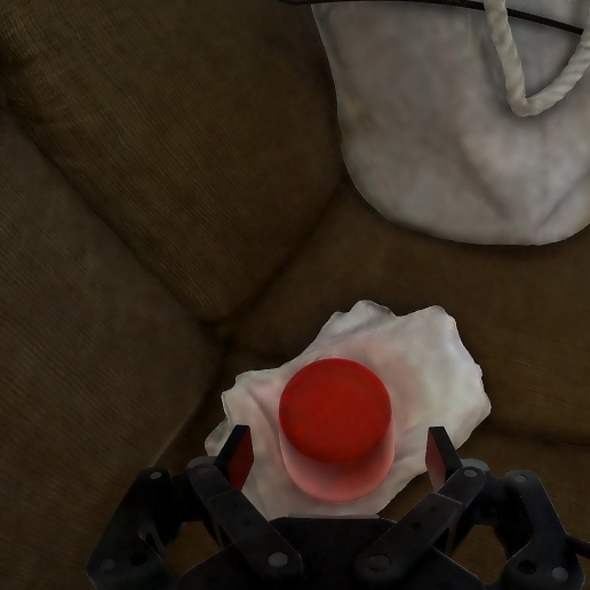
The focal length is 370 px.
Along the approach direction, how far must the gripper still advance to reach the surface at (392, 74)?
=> 11.1 cm
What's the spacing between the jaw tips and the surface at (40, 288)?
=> 20.7 cm
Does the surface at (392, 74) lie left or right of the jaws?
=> right
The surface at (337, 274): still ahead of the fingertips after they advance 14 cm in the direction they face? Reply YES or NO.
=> YES
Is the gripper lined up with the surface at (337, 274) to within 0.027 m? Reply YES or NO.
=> NO
